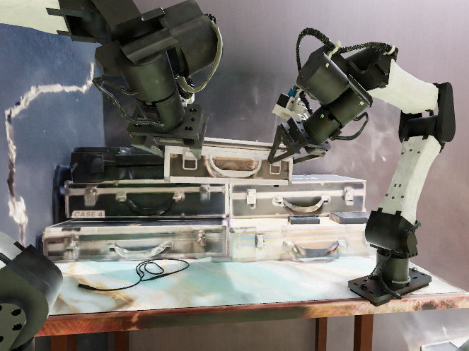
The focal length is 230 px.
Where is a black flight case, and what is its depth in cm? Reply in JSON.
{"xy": [209, 203], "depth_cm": 73.4}
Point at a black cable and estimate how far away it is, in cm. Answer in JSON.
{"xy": [91, 288], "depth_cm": 47.4}
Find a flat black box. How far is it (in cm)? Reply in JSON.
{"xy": [350, 219], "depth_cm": 68.1}
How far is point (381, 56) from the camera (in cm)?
37.0
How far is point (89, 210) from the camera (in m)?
0.687
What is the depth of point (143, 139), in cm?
35.8
